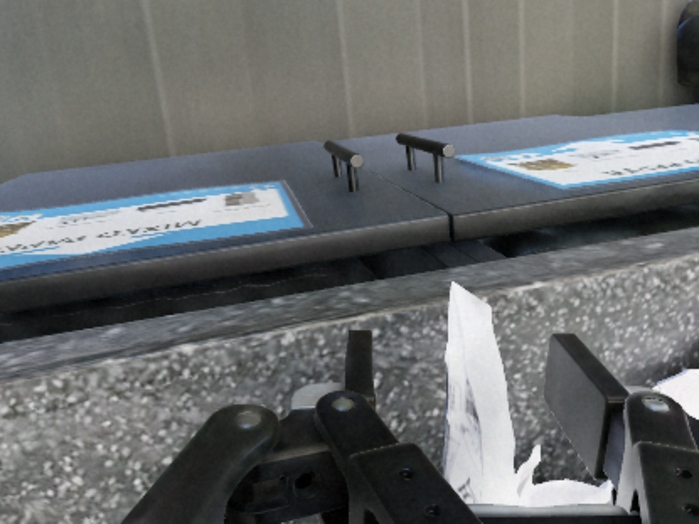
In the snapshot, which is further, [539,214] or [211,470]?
[539,214]

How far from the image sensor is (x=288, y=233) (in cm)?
38.6

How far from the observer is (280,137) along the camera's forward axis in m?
1.024

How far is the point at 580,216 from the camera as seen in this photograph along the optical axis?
41.5cm

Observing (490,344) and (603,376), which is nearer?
(603,376)

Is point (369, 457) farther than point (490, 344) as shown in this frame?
No

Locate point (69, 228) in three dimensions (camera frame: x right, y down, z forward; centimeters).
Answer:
(-21.8, -2.7, 46.6)

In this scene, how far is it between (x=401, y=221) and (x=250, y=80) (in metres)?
0.693

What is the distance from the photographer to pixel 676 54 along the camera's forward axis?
1130 mm

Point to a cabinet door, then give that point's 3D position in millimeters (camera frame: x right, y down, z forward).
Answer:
[149,204], at (-179, -52, 531)

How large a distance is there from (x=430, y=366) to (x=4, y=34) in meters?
0.962

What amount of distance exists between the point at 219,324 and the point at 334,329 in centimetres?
4.1

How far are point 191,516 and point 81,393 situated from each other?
4.61 inches

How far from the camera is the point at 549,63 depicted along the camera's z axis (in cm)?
108.3

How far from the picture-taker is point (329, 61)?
100.4 cm

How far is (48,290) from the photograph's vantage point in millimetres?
355

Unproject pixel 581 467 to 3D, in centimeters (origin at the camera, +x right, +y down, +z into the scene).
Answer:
(9.7, 8.5, 24.2)

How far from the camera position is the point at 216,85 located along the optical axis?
97.9 cm
